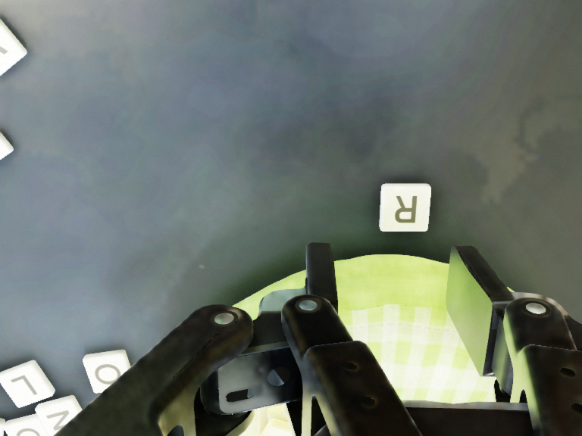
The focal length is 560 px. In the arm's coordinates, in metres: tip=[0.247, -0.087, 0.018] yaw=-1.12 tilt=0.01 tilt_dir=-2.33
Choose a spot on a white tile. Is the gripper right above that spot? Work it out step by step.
White tile: at (396, 208)
Where the gripper would land: (368, 212)
Error right in the image ≈ 0.010 m
Error up in the image ≈ 0.003 m
Image right, in the arm's axes = (cos(yaw), sin(yaw)) = (cos(-1.12), sin(-1.12)) = (0.436, -0.900)
Image up, in the arm's axes = (-sin(yaw), cos(yaw)) = (0.900, 0.436)
Move = error right * image right + error up * image up = 0.010 * (0.436, -0.900) + 0.003 * (0.900, 0.436) = (0.007, -0.008) m
New position = tip + move = (0.247, -0.087) + (0.007, -0.008) = (0.254, -0.095) m
Length of the move = sqrt(0.007^2 + (-0.008)^2) = 0.011 m
Lined up (within 0.02 m)? 0.011 < 0.02, so yes
